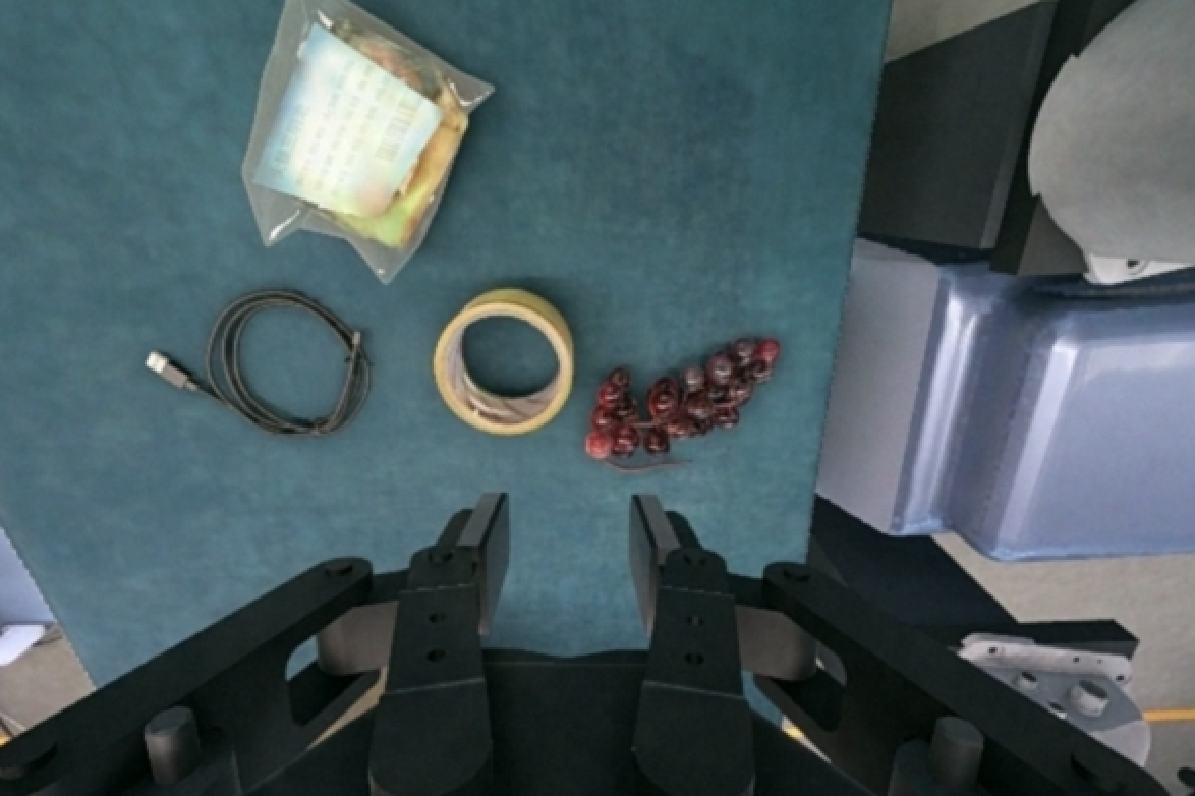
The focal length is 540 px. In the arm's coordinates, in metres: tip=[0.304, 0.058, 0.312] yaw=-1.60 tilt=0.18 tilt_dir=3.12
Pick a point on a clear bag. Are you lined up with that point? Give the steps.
Clear bag: at (361, 131)
Spot straight below the gripper: (572, 319)
Offset right in the picture ≈ -0.121 m
Offset up in the picture ≈ 0.116 m
Picture right, in the arm's axes = (cos(yaw), sin(yaw)) = (cos(-1.60), sin(-1.60)) = (-0.029, -1.000)
Picture up, in the arm's axes = (-sin(yaw), cos(yaw)) = (1.000, -0.029)
Move = offset right · picture right + offset up · picture up = -0.121 · (-0.029, -1.000) + 0.116 · (1.000, -0.029) = (0.120, 0.118) m
Goal = tip + move = (0.304, 0.058) + (0.120, 0.118) = (0.424, 0.176) m
Distance to move = √(0.120² + 0.118²) = 0.168 m
Lined up (within 0.02 m)? 0.168 ≥ 0.02, so no
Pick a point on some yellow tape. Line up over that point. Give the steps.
Yellow tape: at (459, 385)
Spot straight below the gripper: (572, 319)
Offset right in the picture ≈ -0.081 m
Offset up in the picture ≈ -0.041 m
Picture right, in the arm's axes = (cos(yaw), sin(yaw)) = (cos(-1.60), sin(-1.60)) = (-0.029, -1.000)
Picture up, in the arm's axes = (-sin(yaw), cos(yaw)) = (1.000, -0.029)
Move = offset right · picture right + offset up · picture up = -0.081 · (-0.029, -1.000) + (-0.041) · (1.000, -0.029) = (-0.039, 0.082) m
Goal = tip + move = (0.304, 0.058) + (-0.039, 0.082) = (0.265, 0.140) m
Distance to move = √((-0.039)² + 0.082²) = 0.091 m
Already lined up (within 0.02 m)? 0.091 ≥ 0.02, so no
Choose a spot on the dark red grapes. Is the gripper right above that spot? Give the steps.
Dark red grapes: at (626, 442)
Spot straight below the gripper: (572, 319)
Offset right in the picture ≈ 0.039 m
Offset up in the picture ≈ -0.079 m
Picture right, in the arm's axes = (cos(yaw), sin(yaw)) = (cos(-1.60), sin(-1.60)) = (-0.029, -1.000)
Picture up, in the arm's axes = (-sin(yaw), cos(yaw)) = (1.000, -0.029)
Move = offset right · picture right + offset up · picture up = 0.039 · (-0.029, -1.000) + (-0.079) · (1.000, -0.029) = (-0.080, -0.037) m
Goal = tip + move = (0.304, 0.058) + (-0.080, -0.037) = (0.224, 0.021) m
Distance to move = √((-0.080)² + (-0.037)²) = 0.088 m
Lined up (within 0.02 m)? 0.088 ≥ 0.02, so no
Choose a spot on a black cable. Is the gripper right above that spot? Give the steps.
Black cable: at (155, 361)
Spot straight below the gripper: (572, 319)
Offset right in the picture ≈ -0.312 m
Offset up in the picture ≈ -0.034 m
Picture right, in the arm's axes = (cos(yaw), sin(yaw)) = (cos(-1.60), sin(-1.60)) = (-0.029, -1.000)
Picture up, in the arm's axes = (-sin(yaw), cos(yaw)) = (1.000, -0.029)
Move = offset right · picture right + offset up · picture up = -0.312 · (-0.029, -1.000) + (-0.034) · (1.000, -0.029) = (-0.025, 0.313) m
Goal = tip + move = (0.304, 0.058) + (-0.025, 0.313) = (0.279, 0.371) m
Distance to move = √((-0.025)² + 0.313²) = 0.314 m
Lined up (within 0.02 m)? 0.314 ≥ 0.02, so no
